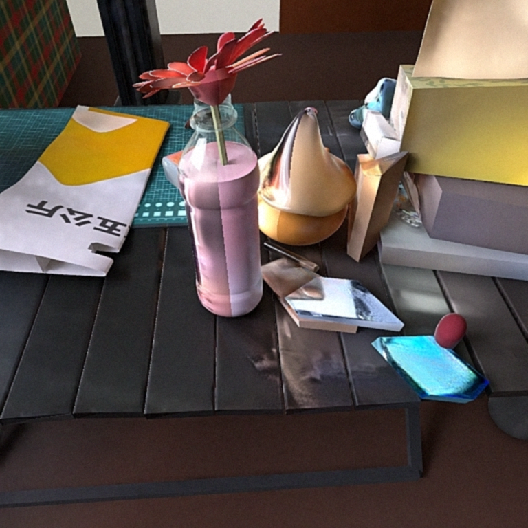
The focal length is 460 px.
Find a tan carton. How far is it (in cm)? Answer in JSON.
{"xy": [371, 212], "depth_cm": 44.6}
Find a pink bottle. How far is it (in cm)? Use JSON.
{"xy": [226, 154], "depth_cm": 32.1}
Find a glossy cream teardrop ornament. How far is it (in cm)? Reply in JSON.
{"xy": [293, 170], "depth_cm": 44.2}
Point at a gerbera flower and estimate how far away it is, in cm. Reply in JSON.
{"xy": [211, 91], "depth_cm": 29.4}
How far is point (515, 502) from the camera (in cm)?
76.1
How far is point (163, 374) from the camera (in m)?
0.40
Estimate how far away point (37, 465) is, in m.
0.80
